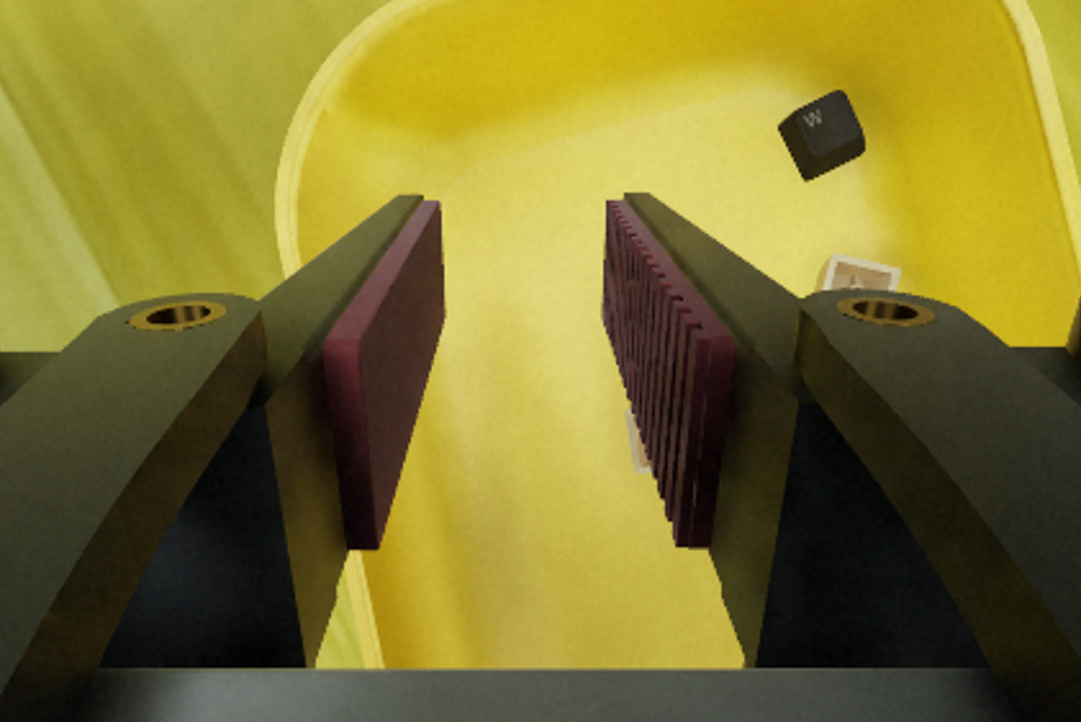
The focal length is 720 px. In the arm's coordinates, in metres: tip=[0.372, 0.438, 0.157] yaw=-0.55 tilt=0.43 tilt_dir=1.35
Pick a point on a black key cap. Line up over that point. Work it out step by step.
Black key cap: pixel (825, 147)
Where the gripper would land: (564, 308)
Gap right in the picture ≈ 0.070 m
Gap up in the picture ≈ 0.039 m
Picture right, in the arm's axes = (cos(yaw), sin(yaw)) = (cos(-0.55), sin(-0.55)) = (0.853, -0.523)
Picture up, in the arm's axes = (-sin(yaw), cos(yaw)) = (0.523, 0.853)
Move = gap right * picture right + gap up * picture up = 0.070 * (0.853, -0.523) + 0.039 * (0.523, 0.853) = (0.080, -0.003) m
Target = tip + move = (0.372, 0.438) + (0.080, -0.003) = (0.452, 0.435) m
Length of the move = sqrt(0.080^2 + (-0.003)^2) = 0.080 m
Lined up already (within 0.02 m)? 0.080 >= 0.02, so no
